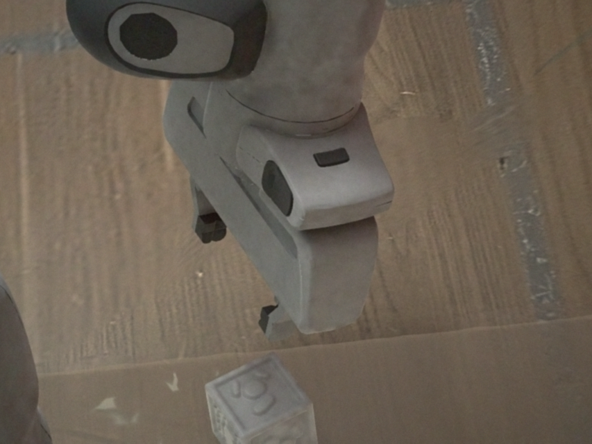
Give the depth of point (198, 200) relative to the camera. Use m. Round it. Number only.
=> 1.6
What's the straight distance from point (223, 79) over to point (515, 127)? Use m. Round it. Number only.
=> 0.5
Does point (223, 79) or point (515, 127) sit farther from the camera?
=> point (515, 127)
If I'm looking through this camera, how far away is point (291, 172)? Use m. Round it. Number only.
=> 1.4
i need the depth for point (506, 231)
Use m. Round it. Number only.
=> 1.8
How far away does point (199, 221) sit from the point where this was shot? Use m. Round it. Number only.
=> 1.6
Does point (502, 10) lie beyond 1 m of the camera? Answer yes or no.
=> Yes
Tell me the distance between point (198, 200) and point (506, 231). Use m. Round it. Number only.
=> 0.3
